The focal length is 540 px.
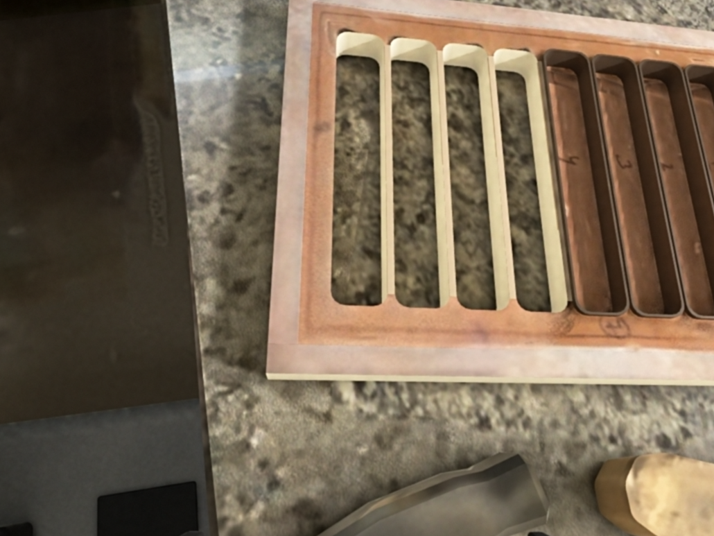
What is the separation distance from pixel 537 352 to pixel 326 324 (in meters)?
0.080

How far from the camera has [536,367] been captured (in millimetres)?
198

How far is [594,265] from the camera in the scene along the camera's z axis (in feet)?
0.737

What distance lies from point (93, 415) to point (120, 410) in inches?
1.66

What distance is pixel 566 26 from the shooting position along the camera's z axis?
258mm

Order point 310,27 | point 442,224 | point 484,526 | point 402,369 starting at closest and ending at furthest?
1. point 484,526
2. point 402,369
3. point 442,224
4. point 310,27

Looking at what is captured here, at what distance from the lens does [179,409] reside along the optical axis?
0.924 metres

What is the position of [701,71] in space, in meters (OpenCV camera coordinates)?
(0.171, -0.097, 0.260)

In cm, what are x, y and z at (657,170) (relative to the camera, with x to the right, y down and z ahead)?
(13.3, -4.3, 23.2)

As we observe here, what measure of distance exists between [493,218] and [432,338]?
0.212 ft

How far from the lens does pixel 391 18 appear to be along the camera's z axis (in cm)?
24.8

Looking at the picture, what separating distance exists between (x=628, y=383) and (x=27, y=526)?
92.3 centimetres

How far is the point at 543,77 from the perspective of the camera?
246mm

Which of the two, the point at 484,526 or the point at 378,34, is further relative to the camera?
the point at 378,34

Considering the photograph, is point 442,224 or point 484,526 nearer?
point 484,526

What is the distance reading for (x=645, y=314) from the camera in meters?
0.208

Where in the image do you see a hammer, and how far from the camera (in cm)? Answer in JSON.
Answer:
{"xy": [470, 516], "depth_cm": 17.0}

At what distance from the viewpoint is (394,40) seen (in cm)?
24.4
